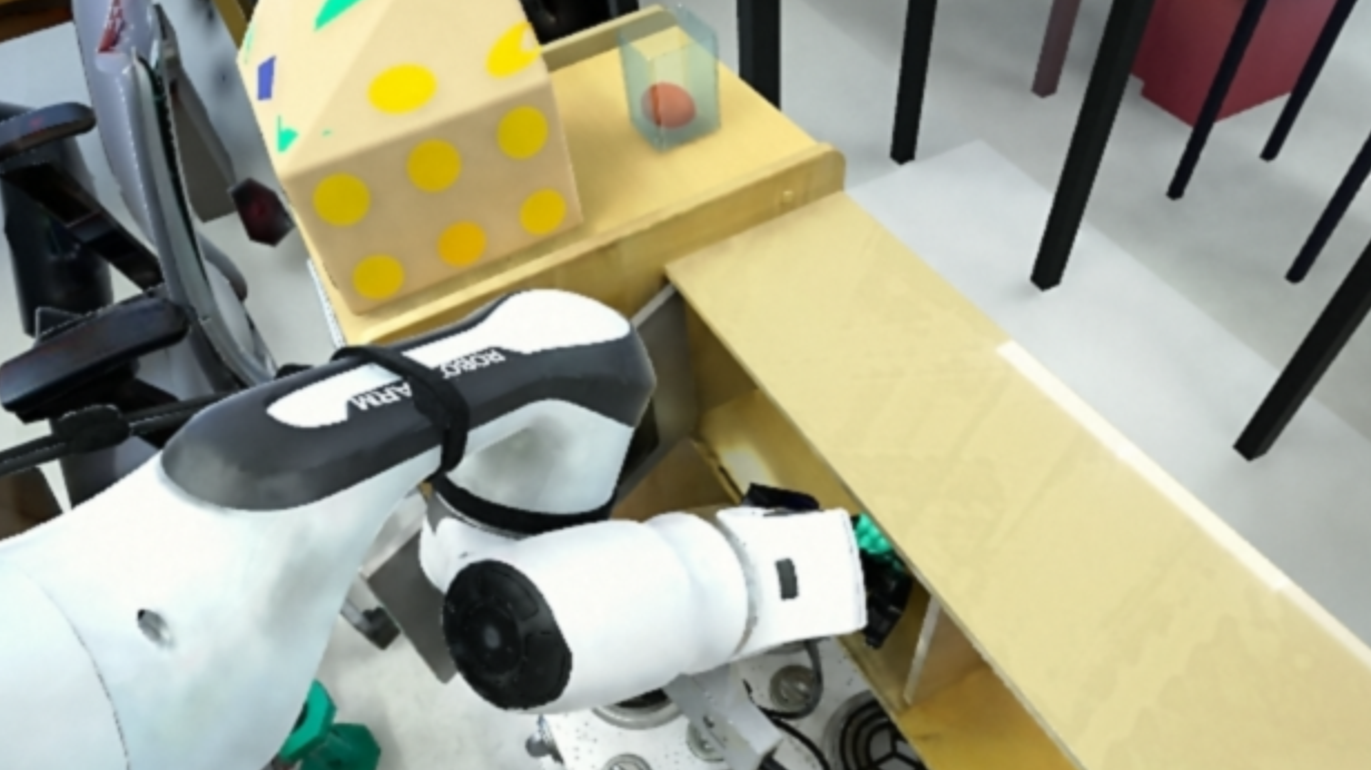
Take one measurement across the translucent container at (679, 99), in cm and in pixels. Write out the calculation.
True size ≈ 7.3 cm
Opposite edges: (625, 86), (718, 71)
Size in the image = √((718 - 625)² + (86 - 71)²) = 94 px
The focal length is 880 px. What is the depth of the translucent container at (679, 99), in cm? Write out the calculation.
Depth = focal length · true size / size in the image = 880 · 7.3 / 94 = 68.3 cm
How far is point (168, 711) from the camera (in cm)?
24.9
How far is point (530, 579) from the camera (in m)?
0.370
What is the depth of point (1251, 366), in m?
1.758
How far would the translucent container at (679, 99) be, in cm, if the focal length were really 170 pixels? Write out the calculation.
Depth = focal length · true size / size in the image = 170 · 7.3 / 94 = 13.2 cm
